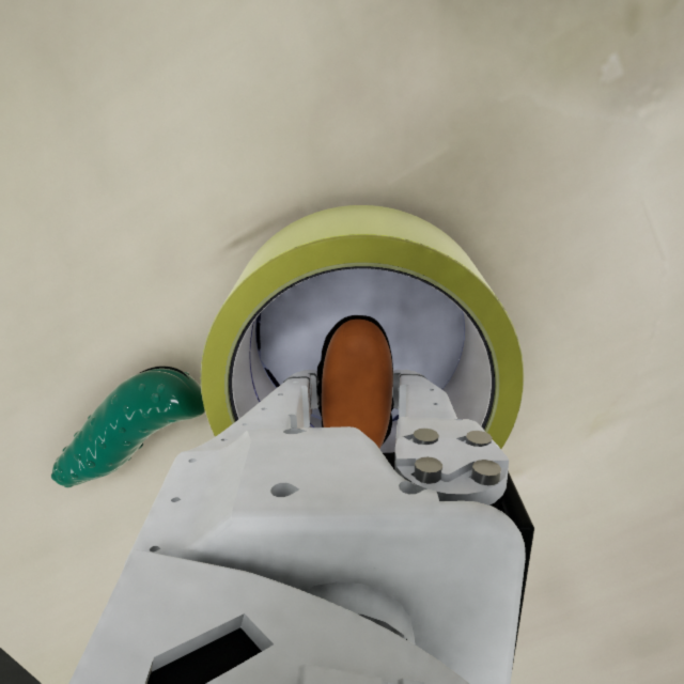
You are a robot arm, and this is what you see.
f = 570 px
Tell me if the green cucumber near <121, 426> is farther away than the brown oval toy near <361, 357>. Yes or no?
Yes

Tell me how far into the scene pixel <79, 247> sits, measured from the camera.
~20.4 cm

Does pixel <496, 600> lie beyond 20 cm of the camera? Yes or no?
No

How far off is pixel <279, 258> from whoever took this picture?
~15.7 cm

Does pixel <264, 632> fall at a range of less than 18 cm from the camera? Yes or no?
Yes

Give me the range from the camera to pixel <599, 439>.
~23.3 cm

